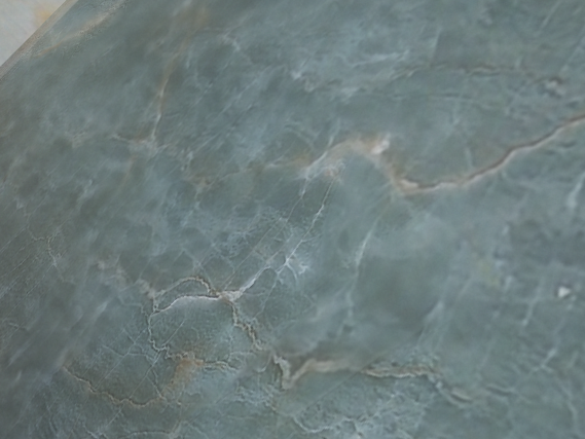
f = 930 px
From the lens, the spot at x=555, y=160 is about 10 inches away.
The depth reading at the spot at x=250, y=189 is 13 inches.
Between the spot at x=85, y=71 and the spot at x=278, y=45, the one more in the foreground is the spot at x=278, y=45.
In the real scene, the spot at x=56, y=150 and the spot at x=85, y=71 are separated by 2 inches, point to point.
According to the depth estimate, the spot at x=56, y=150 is 18 inches from the camera.
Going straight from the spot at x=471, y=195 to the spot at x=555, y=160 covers 1 inch.
